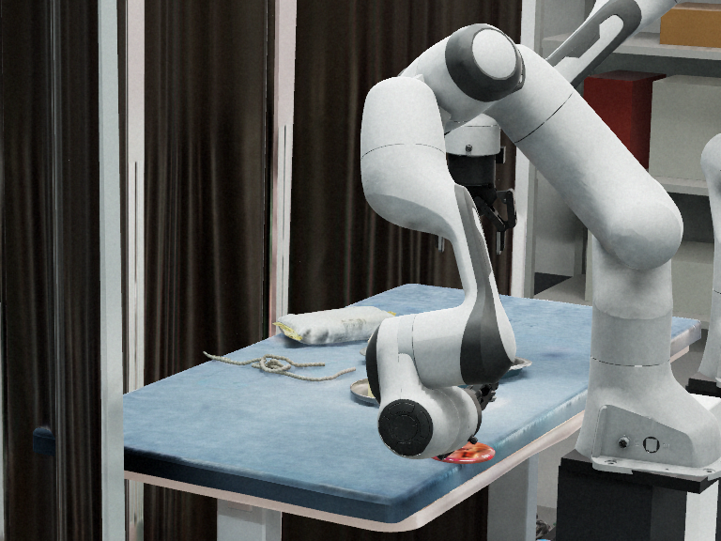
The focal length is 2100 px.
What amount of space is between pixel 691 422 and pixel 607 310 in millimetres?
189

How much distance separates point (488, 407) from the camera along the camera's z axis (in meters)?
3.194

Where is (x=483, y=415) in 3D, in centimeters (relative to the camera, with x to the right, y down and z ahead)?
(18.5, 21.8, 314.8)

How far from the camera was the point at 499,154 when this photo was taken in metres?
3.367

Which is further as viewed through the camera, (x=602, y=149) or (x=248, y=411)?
(x=248, y=411)

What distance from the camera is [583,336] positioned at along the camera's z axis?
11.949 feet

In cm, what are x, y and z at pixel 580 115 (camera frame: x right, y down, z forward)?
(29.5, -20.8, 280.5)

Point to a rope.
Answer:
(288,366)

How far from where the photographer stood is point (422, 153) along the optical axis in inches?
104.24

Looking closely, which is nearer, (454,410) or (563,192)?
(454,410)

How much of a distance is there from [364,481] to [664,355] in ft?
1.466

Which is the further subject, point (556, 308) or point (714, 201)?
point (556, 308)

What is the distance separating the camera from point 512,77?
270.4 cm

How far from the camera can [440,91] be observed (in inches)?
107.15

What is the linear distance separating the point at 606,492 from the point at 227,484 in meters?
0.522

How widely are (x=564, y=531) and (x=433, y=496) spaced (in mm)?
214

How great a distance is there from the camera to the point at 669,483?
2.823m

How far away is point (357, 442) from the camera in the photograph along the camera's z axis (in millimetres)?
2999
